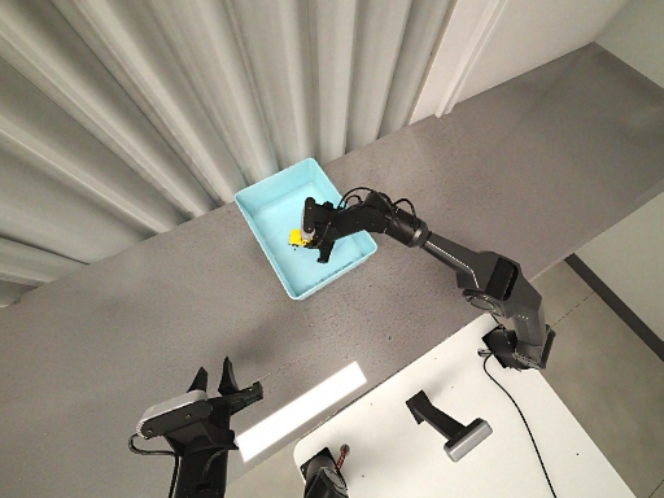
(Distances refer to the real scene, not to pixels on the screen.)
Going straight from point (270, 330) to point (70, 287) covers 54.0 cm.
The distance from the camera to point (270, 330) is 61.5 cm.
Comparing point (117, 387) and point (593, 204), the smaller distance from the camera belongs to point (117, 387).
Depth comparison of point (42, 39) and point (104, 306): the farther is point (104, 306).
